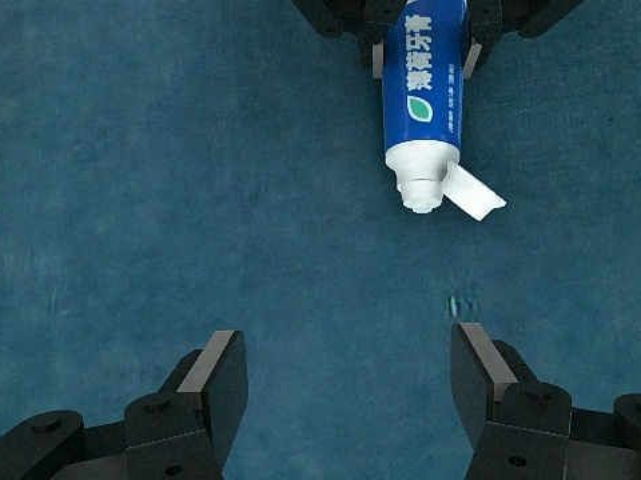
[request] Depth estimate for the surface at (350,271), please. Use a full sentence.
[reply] From the viewpoint of this photo, the surface at (350,271) is 11.5 inches away.
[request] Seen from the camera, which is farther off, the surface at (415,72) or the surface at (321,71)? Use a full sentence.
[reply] From the camera's viewpoint, the farther of the surface at (415,72) and the surface at (321,71) is the surface at (321,71).
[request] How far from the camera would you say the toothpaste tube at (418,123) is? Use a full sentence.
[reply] The toothpaste tube at (418,123) appears at a camera distance of 10.3 inches.
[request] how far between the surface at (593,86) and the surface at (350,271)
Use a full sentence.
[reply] A string stretched from the surface at (593,86) to the surface at (350,271) would measure 6.6 inches.
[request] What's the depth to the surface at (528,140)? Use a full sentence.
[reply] The distance from the camera to the surface at (528,140) is 11.7 inches.
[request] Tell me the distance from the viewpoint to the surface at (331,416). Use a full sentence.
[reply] The camera sees the surface at (331,416) at a depth of 11.0 inches.
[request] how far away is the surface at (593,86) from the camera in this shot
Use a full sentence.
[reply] The range from the camera to the surface at (593,86) is 11.8 inches.
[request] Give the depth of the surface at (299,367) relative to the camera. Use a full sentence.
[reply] The range from the camera to the surface at (299,367) is 11.2 inches.
